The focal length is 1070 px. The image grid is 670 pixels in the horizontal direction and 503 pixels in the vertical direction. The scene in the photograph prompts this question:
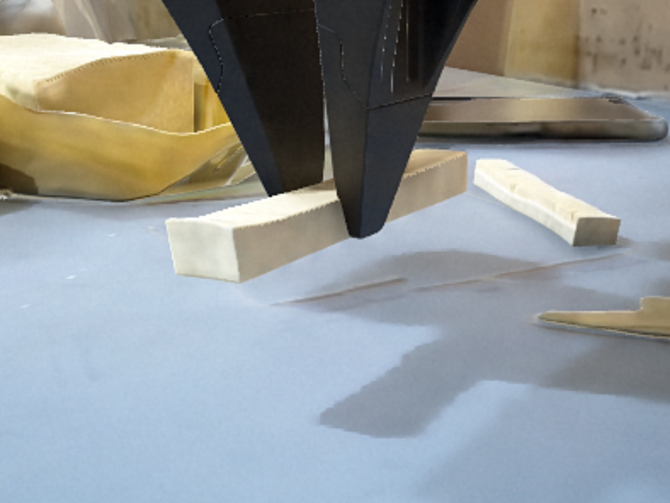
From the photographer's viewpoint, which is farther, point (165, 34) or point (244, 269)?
point (165, 34)

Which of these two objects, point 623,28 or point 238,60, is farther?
point 623,28

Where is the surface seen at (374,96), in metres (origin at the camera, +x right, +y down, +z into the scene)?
(0.008, -0.032, 0.223)

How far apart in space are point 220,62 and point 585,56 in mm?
535

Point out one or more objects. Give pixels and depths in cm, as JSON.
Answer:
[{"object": "cream rectangular stick", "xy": [262, 242], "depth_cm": 21.9}, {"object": "phone", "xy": [568, 124], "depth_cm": 54.7}]

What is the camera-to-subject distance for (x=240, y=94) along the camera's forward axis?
0.789ft

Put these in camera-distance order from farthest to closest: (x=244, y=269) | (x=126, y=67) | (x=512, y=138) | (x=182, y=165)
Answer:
(x=512, y=138) > (x=126, y=67) > (x=182, y=165) > (x=244, y=269)

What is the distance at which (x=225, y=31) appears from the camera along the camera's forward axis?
0.23 metres

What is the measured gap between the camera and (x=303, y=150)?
0.26m

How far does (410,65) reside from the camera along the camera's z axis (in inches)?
9.25

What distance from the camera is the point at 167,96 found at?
512 millimetres

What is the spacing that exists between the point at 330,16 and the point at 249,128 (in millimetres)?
41

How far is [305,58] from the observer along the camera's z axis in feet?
0.83

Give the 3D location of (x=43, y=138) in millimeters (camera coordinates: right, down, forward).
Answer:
(-121, -47, 439)

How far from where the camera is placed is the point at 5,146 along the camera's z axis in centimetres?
44.0

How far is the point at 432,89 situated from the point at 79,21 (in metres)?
0.50

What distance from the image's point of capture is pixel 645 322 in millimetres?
296

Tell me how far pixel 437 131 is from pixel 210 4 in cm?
32.3
